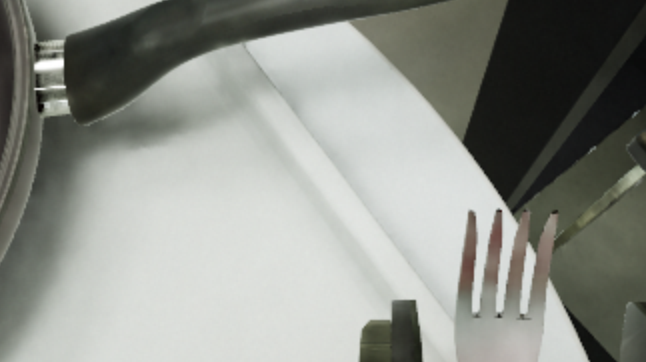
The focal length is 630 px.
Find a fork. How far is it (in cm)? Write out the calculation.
Position in the image: (513, 353)
Opposite edges: (454, 326), (541, 337)
Apparent size = sqrt((541 - 454)^2 + (337 - 326)^2) = 88 px
Physical size: about 2.4 cm
Depth = focal length * physical size / apparent size = 630 * 2.4 / 88 = 17.2 cm
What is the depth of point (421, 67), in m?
1.138
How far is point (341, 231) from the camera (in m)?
0.285
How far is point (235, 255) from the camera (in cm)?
29.5
